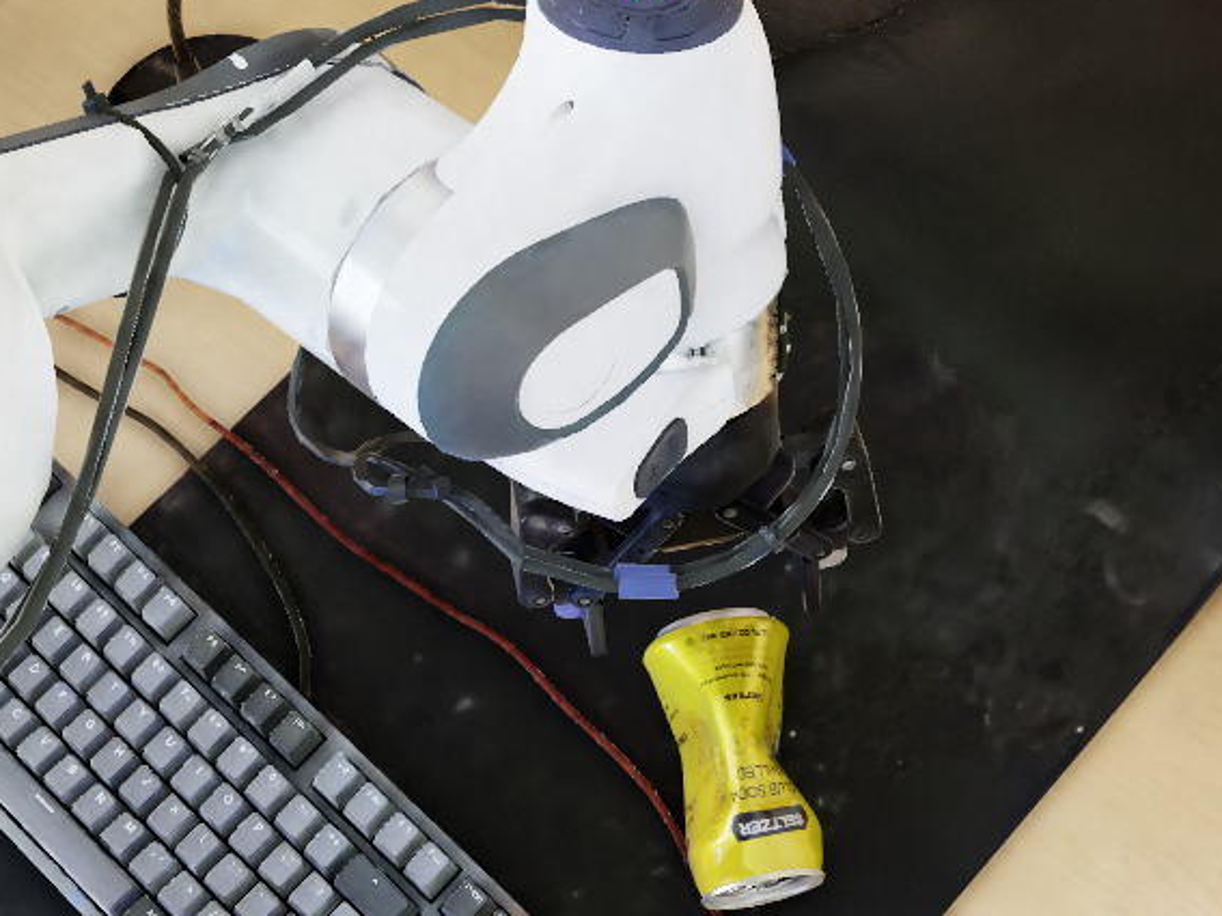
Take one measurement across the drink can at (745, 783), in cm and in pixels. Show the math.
Actual size ≈ 12.8 cm
Opposite edges: (708, 612), (771, 900)
Size in the image = √((771 − 708)² + (900 − 612)²) = 295 px
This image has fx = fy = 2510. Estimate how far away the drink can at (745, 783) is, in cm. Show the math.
Depth = focal length × actual size / size in the image = 2510 × 12.8 / 295 = 108.9 cm
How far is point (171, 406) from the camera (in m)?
1.225
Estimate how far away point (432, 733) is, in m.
1.139
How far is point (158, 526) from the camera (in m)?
1.192
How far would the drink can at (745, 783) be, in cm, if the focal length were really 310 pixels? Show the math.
Depth = focal length × actual size / size in the image = 310 × 12.8 / 295 = 13.5 cm
